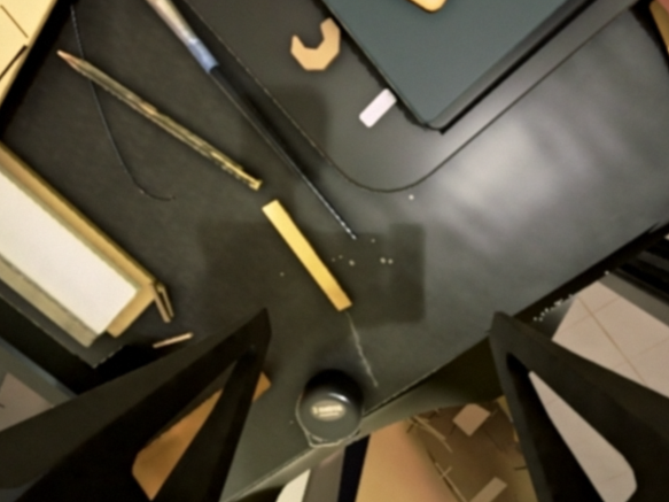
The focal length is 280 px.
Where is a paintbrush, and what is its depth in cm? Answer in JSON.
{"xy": [207, 60], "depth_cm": 15.6}
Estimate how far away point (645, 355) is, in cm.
100.8
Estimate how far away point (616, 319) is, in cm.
97.7
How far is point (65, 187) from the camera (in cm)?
19.3
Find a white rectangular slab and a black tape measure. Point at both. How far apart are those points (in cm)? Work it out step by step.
White rectangular slab: at (7, 248), depth: about 19.7 cm
Black tape measure: at (331, 404), depth: about 20.2 cm
Difference across the image: about 25.2 cm
Depth difference = 20.2 - 19.7 = 0.5 cm
Distance = sqrt(difference across the image^2 + depth difference^2) = sqrt(25.2^2 + 0.5^2) = 25.2 cm
